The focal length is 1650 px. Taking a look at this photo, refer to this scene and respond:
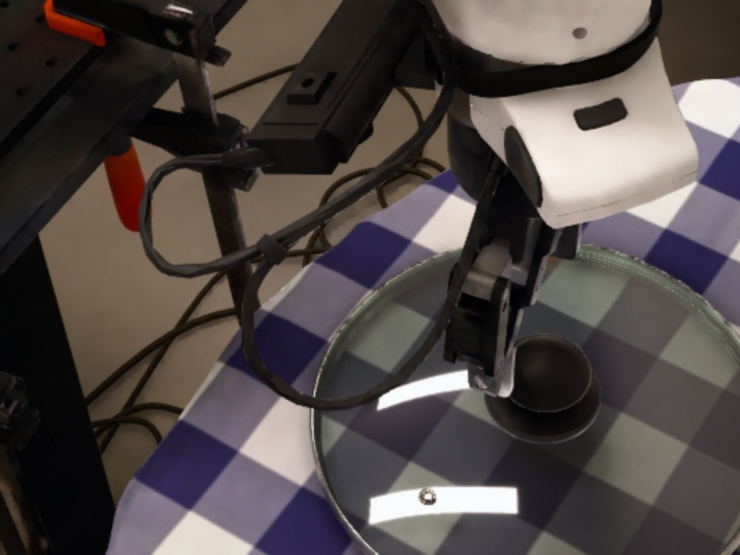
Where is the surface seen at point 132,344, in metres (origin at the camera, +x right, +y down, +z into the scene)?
(-0.268, 0.076, 1.867)

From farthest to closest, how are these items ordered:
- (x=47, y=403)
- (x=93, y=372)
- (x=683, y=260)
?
(x=93, y=372)
(x=47, y=403)
(x=683, y=260)

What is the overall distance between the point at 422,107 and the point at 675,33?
35.8 cm

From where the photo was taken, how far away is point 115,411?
1.810m

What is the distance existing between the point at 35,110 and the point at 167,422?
95.9 cm

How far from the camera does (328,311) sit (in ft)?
3.097

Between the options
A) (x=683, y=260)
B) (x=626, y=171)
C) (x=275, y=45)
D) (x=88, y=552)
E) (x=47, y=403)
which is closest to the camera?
(x=626, y=171)

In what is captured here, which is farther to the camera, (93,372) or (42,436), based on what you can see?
(93,372)

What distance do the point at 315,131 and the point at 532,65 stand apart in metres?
0.095

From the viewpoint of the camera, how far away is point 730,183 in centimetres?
99.8

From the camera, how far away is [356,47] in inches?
27.48

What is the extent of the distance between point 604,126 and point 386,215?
369 millimetres

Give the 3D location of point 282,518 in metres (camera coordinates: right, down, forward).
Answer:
(-0.045, 0.125, 0.859)

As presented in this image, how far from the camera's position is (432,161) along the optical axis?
79.53 inches

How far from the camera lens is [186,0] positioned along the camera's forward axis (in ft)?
3.068

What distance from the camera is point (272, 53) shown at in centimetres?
216.3

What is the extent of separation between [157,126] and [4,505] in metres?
0.327

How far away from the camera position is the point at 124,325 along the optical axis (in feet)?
6.184

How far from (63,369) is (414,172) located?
968 mm

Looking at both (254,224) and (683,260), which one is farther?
(254,224)

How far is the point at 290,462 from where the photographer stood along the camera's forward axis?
0.880 metres

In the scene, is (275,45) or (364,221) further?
(275,45)

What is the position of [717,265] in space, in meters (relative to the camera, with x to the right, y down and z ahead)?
(0.201, -0.007, 0.958)
